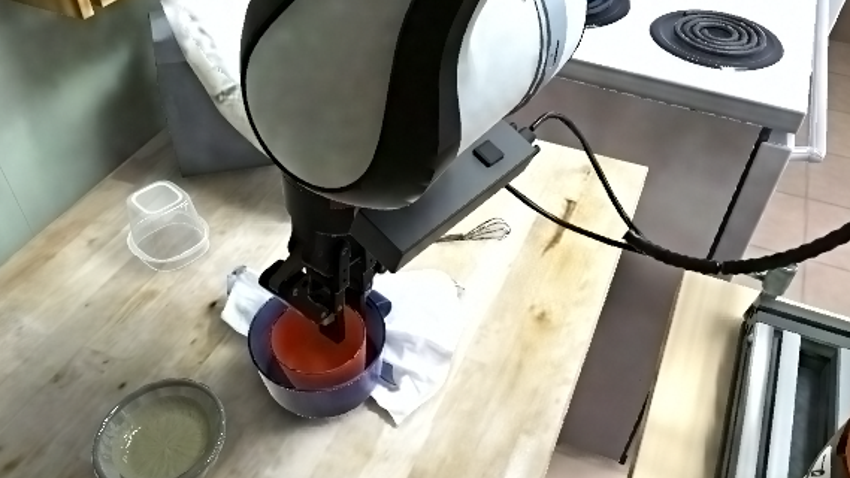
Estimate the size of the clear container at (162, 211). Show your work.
Real size ≈ 7.8 cm
Opposite edges: (136, 191), (188, 262)
Size in pixels = √((188 - 136)² + (262 - 191)²) = 88 px
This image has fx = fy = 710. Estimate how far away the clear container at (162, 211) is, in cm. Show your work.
Distance = focal length × real size / size in pixels = 710 × 7.8 / 88 = 62.9 cm
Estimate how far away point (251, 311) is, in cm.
60.9
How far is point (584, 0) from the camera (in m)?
0.340
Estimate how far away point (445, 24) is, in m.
0.231
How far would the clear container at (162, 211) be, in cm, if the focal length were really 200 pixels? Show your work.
Distance = focal length × real size / size in pixels = 200 × 7.8 / 88 = 17.7 cm
